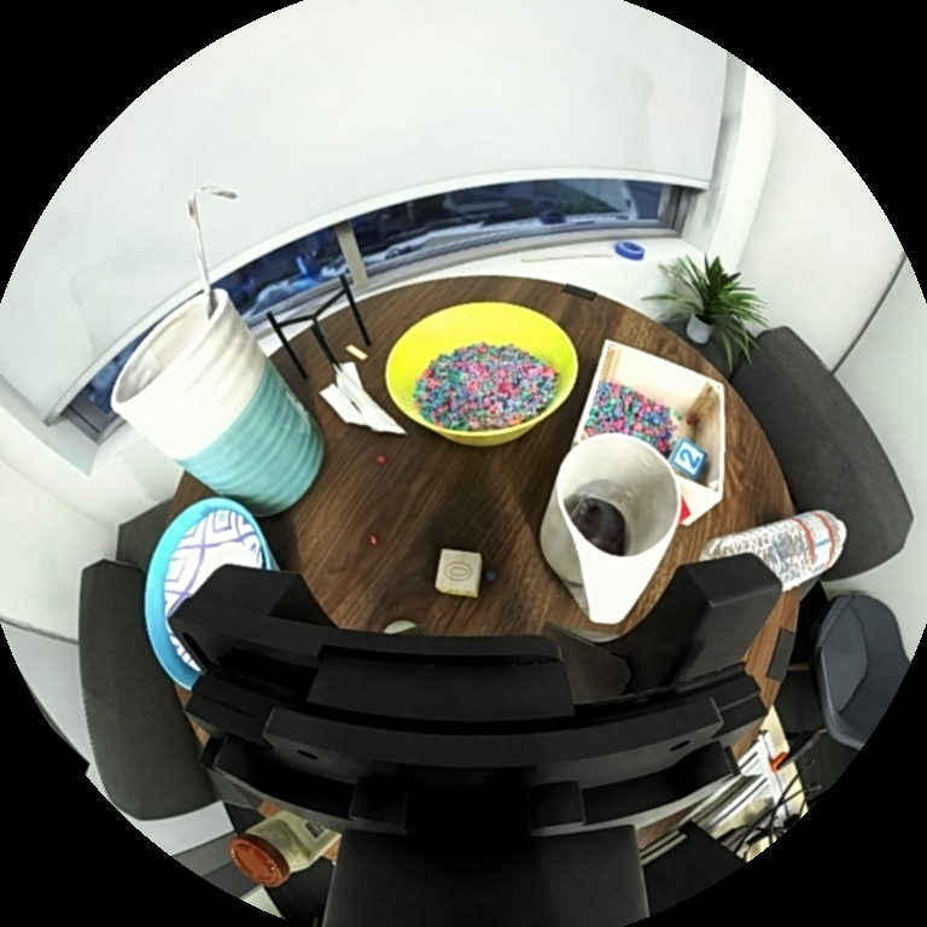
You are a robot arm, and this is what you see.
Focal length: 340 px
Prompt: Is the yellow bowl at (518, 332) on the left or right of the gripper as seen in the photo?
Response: right

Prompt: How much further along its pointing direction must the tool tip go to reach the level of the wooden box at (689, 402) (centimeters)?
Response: ~20.3 cm

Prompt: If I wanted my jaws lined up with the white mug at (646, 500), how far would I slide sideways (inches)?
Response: 4.6 in to the right

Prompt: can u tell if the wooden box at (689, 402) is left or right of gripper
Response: right

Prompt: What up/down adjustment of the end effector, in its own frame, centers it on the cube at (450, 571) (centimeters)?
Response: 3.6 cm down

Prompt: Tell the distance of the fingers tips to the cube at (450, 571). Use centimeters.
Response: ~9.7 cm

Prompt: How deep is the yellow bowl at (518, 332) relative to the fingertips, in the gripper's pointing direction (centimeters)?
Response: ~26.6 cm

